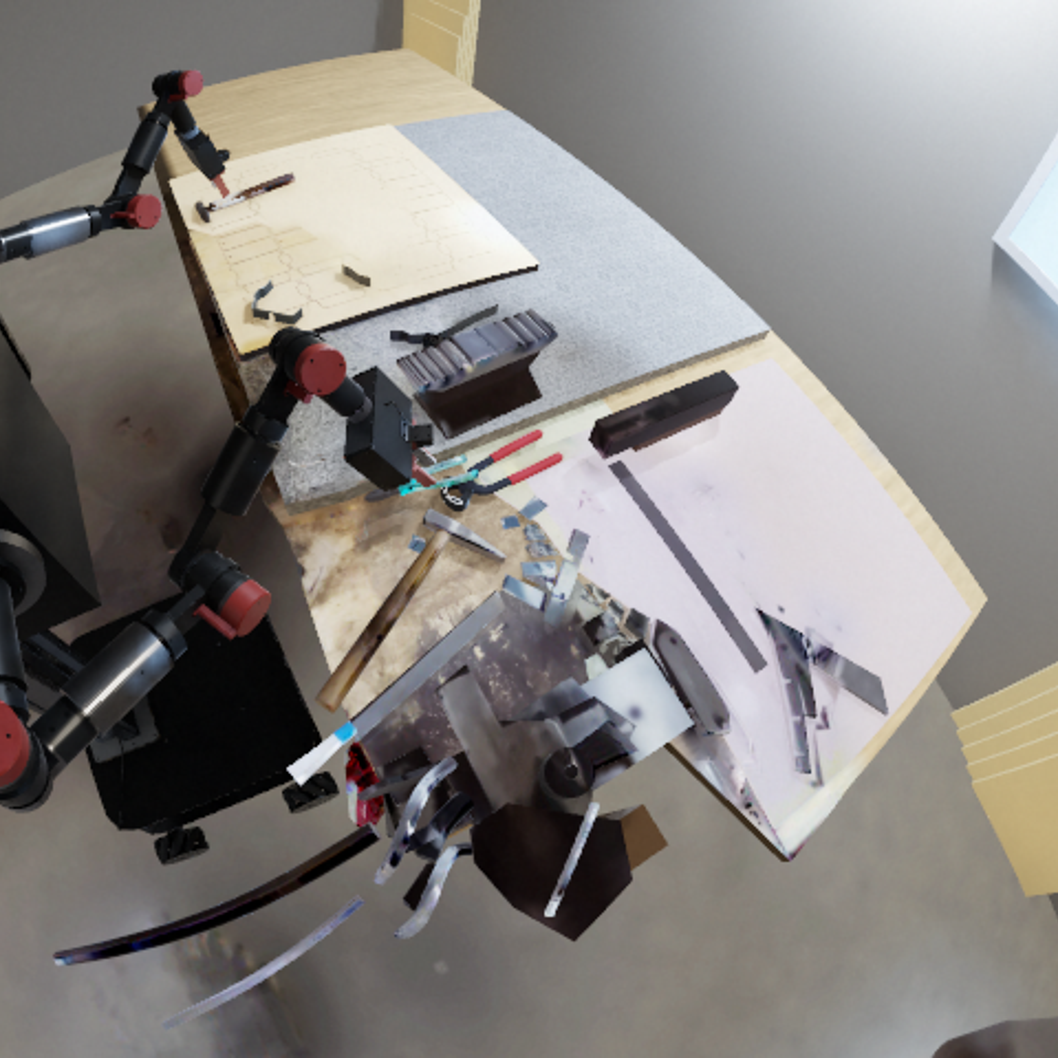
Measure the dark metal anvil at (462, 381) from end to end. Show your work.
Real size ≈ 22.9 cm
Edge pixels: (416, 402), (548, 345)
Size in the image = √((548 - 416)² + (402 - 345)²) = 144 px
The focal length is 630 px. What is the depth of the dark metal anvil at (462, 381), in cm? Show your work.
Distance from the camera = focal length × real size / size in the image = 630 × 22.9 / 144 = 100.2 cm
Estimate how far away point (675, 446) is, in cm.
104.7
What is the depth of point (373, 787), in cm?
59.7
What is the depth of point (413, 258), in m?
1.18
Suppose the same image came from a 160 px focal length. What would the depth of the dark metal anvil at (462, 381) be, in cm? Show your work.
Distance from the camera = focal length × real size / size in the image = 160 × 22.9 / 144 = 25.4 cm
